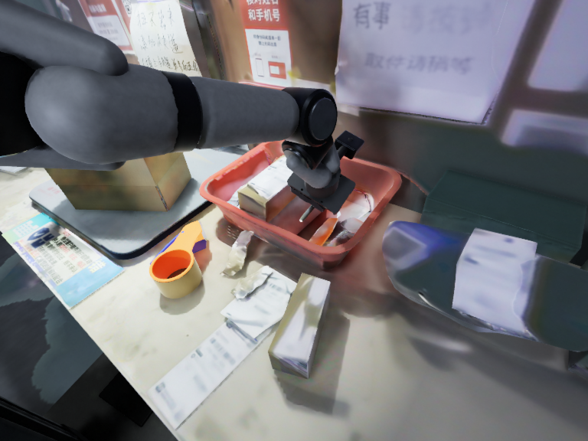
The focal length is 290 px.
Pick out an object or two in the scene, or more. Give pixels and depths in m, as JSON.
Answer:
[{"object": "white paper slip", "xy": [217, 360], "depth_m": 0.460}, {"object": "crumpled label", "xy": [256, 303], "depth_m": 0.524}, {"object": "crumpled wrapper", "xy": [238, 251], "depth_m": 0.605}]

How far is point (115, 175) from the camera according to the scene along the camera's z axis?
65.3cm

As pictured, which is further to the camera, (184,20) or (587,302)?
(184,20)

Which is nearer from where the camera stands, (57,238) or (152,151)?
(152,151)

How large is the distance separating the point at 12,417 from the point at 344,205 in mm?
831

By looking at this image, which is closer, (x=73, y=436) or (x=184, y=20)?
(x=184, y=20)

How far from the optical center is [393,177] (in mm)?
617

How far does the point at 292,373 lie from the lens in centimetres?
42.9

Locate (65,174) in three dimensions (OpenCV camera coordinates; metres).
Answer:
(-0.521, -0.104, 0.672)

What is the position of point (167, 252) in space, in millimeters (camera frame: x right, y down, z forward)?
(-246, 62, 571)

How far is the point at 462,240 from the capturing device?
0.438 metres

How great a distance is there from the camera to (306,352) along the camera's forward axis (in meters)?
0.399

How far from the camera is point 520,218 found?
1.530 ft

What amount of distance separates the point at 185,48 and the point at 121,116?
641mm

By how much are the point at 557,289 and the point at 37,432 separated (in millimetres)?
1024

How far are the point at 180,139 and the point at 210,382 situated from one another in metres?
0.366

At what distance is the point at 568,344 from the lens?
0.353m

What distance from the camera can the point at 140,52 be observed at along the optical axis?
80.4 cm
